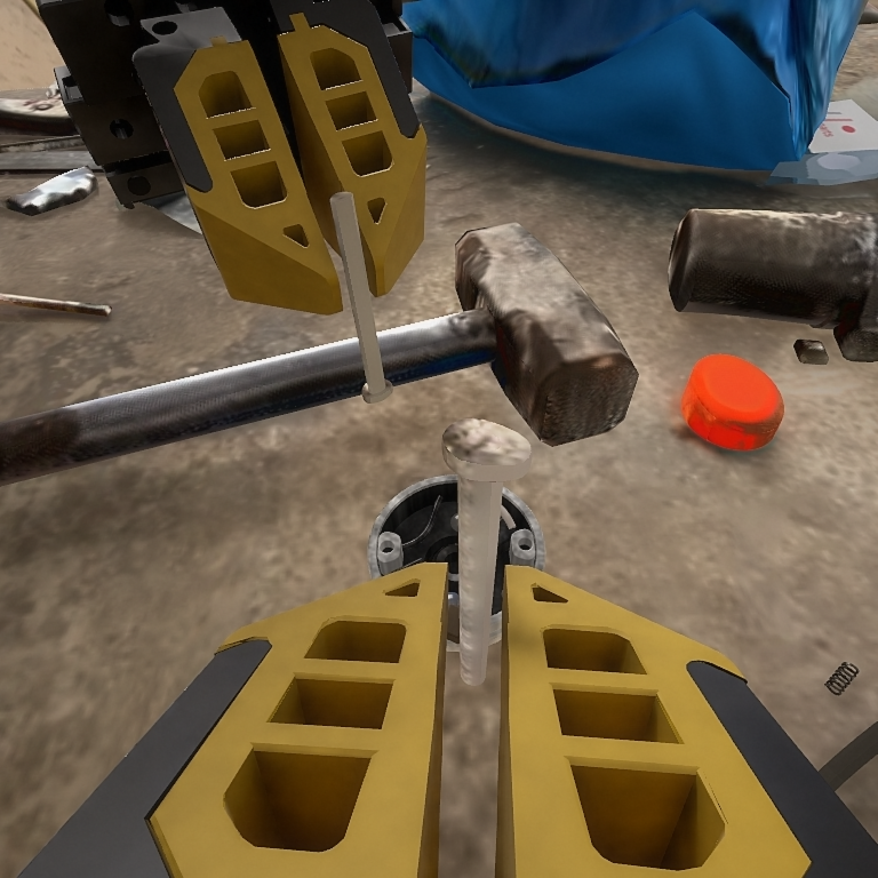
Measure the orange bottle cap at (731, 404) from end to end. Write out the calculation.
Physical span ≈ 3.8 cm
Endpoints: (713, 443), (752, 364)
Span in the image = √((752 - 713)² + (443 - 364)²) = 88 px
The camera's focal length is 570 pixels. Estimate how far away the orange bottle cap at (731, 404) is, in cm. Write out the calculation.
Distance from the camera = focal length × physical span / span in the image = 570 × 3.8 / 88 = 24.6 cm
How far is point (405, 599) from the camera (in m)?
0.078
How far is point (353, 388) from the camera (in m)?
0.238
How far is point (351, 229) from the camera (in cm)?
12.7
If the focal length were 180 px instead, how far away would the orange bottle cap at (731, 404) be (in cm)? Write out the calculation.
Distance from the camera = focal length × physical span / span in the image = 180 × 3.8 / 88 = 7.8 cm
